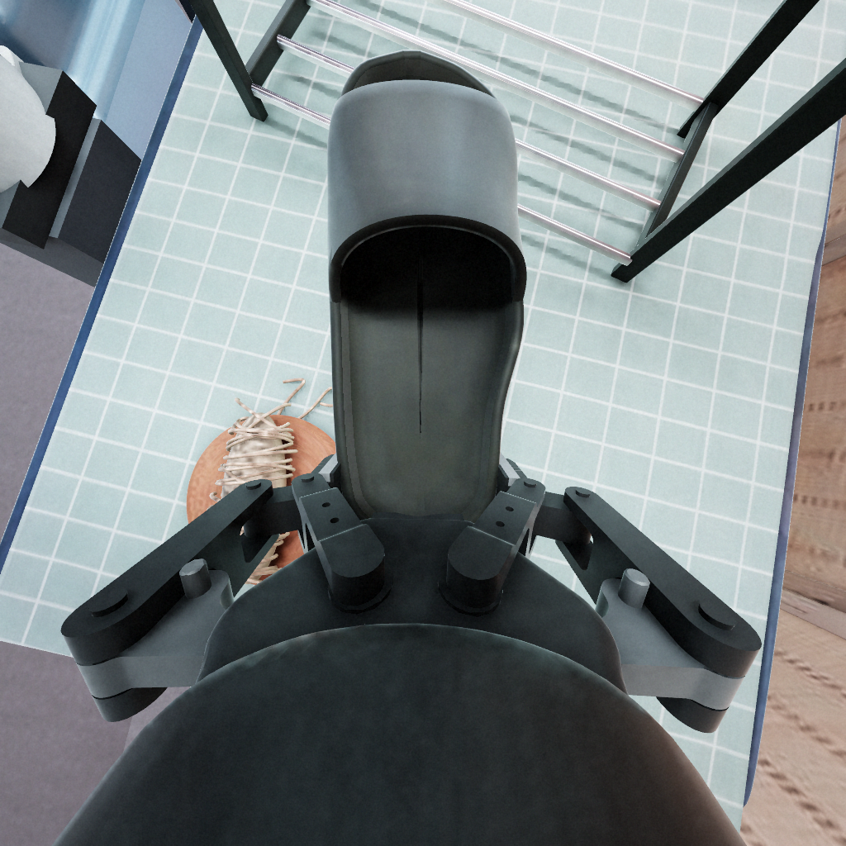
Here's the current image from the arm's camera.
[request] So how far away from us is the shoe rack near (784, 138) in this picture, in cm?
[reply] 13.5 centimetres
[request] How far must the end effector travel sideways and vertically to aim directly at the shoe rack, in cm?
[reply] 19.6 centimetres right / 17.4 centimetres up
